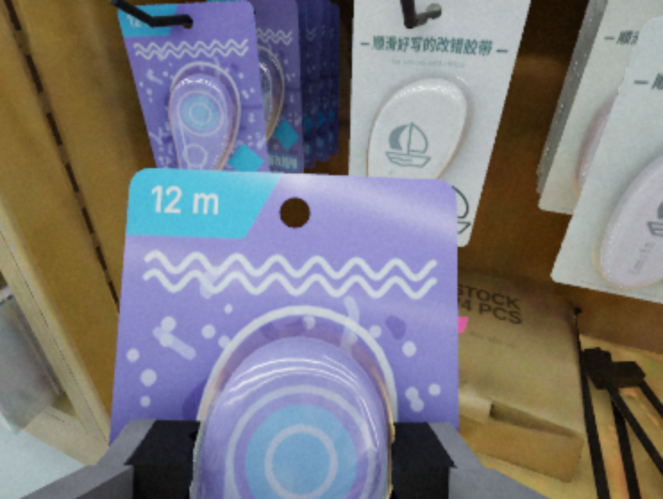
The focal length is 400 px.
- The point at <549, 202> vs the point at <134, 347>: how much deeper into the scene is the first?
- How much farther the point at <549, 202> is than the point at <134, 347> from the camera: 19.8 cm.
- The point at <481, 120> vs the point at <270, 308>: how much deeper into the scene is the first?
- How much farther the point at <481, 120> is than the point at <270, 308> from the camera: 10.3 cm.
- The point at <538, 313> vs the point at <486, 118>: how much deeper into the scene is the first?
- How much farther the point at <538, 313> is than the point at <486, 118> from the camera: 20.1 cm.
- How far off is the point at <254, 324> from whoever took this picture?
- The point at <254, 324> is at a depth of 8.8 cm.
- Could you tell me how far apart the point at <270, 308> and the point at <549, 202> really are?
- The direct distance between the point at <270, 308> and the point at <549, 202> works out to 25.8 cm.
